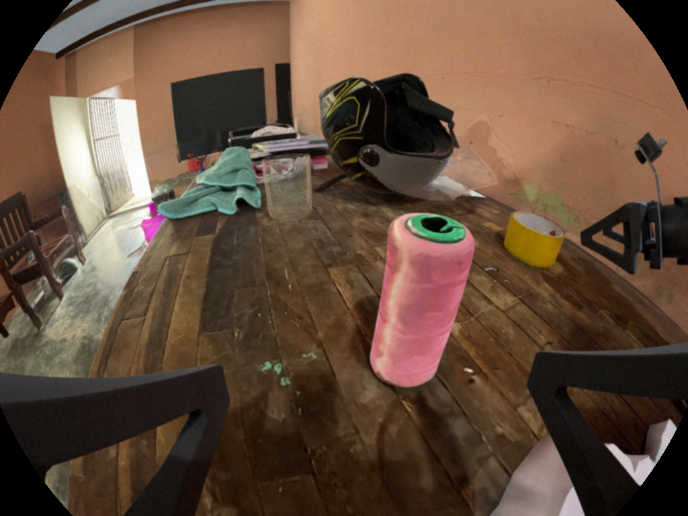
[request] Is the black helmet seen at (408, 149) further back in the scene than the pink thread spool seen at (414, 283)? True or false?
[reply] True
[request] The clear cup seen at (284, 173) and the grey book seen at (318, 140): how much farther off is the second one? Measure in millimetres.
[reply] 287
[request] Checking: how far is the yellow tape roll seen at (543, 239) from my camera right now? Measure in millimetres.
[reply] 266
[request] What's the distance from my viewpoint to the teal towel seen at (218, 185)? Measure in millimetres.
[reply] 491
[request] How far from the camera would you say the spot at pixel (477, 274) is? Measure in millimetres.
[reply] 278
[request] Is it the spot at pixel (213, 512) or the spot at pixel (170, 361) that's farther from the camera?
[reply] spot at pixel (170, 361)
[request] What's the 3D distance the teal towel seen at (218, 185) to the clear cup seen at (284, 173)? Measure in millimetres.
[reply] 222
